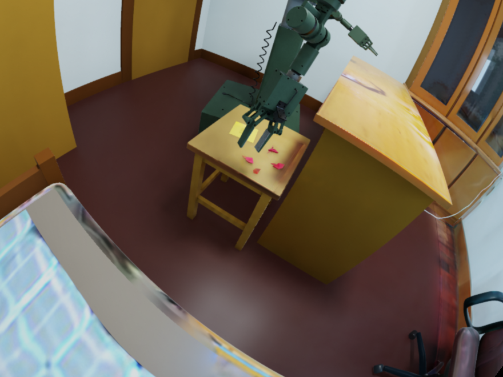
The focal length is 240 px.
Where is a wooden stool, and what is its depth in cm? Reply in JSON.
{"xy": [294, 145], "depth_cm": 93.8}
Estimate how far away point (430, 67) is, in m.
1.197
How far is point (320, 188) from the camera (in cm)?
75.7
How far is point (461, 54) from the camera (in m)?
0.968
